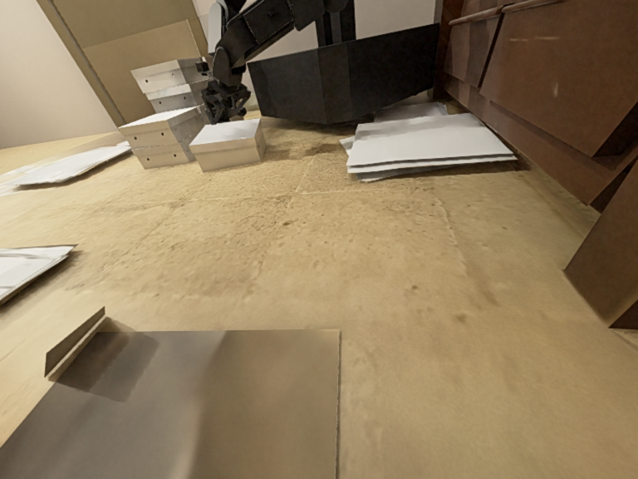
1. Give the depth of the spot at <175, 3> relative to the camera. Round it. Reply in plain English.
Along the camera's viewing axis, the spot at <175, 3> is 134 cm out.
2. Measure how far the box lid at <232, 136> and the spot at <227, 350> are from each other. Round it. Reply in plain English.
The distance from the box lid at <232, 136> to the spot at <227, 350> is 67 cm.
3. Say the depth of the box lid at <232, 136>. Round it. Reply in plain English.
The distance between the lens and the box lid at <232, 136> is 75 cm.
4. The white rectangular board at <456, 137> or the spot at <165, 125>, farther from camera? Reply in plain English.
Of the white rectangular board at <456, 137> and the spot at <165, 125>, the more remote from the camera is the spot at <165, 125>.
5. Is the distance from the camera to the spot at <468, 115> greater than the distance to the spot at <82, 352>? (Y/N)
Y
6. Range to the spot at <352, 281>? Round it. Reply in plain English.
The depth of the spot at <352, 281> is 33 cm.
7. The spot at <569, 155> is how far from the camera? Round it. Reply in plain English.
The camera sees the spot at <569, 155> at a depth of 32 cm.
8. How far is the spot at <227, 350> from me, looking through this camera? Round it. Reply in plain English.
From where the picture was taken, the spot at <227, 350> is about 28 cm away.
